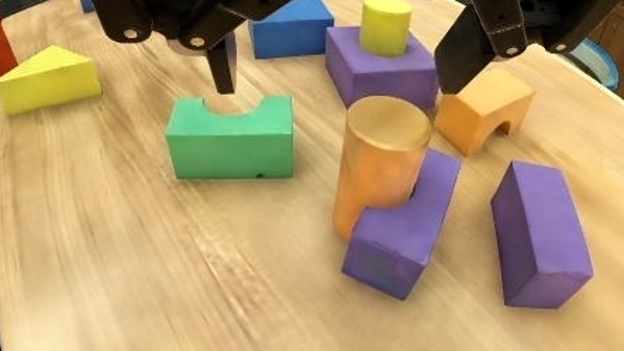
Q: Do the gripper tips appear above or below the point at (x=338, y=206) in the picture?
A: above
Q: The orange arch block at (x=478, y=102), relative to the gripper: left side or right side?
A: right
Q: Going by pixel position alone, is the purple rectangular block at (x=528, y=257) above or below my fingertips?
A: below
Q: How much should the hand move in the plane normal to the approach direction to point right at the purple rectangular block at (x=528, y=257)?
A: right: 3.9 in / down: 3.2 in
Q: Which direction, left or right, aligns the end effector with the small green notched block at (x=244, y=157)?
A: left
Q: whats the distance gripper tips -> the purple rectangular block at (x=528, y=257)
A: 5.0 in
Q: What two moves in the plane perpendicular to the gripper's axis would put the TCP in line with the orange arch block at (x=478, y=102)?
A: right: 4.4 in / up: 0.9 in
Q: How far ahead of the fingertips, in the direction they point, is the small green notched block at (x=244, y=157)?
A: 2.8 in
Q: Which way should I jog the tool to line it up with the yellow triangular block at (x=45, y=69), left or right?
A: left
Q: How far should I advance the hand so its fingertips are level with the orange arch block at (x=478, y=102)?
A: 2.6 in
